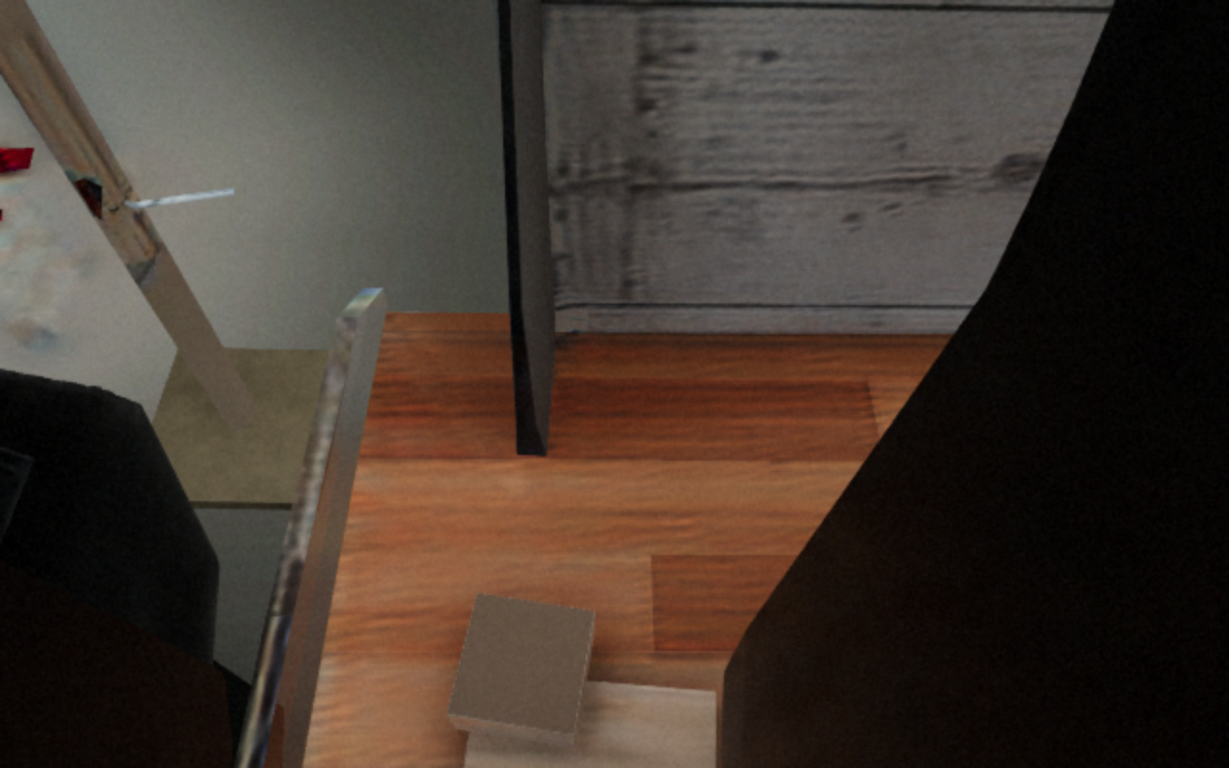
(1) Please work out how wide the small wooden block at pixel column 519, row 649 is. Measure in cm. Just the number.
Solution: 3.0
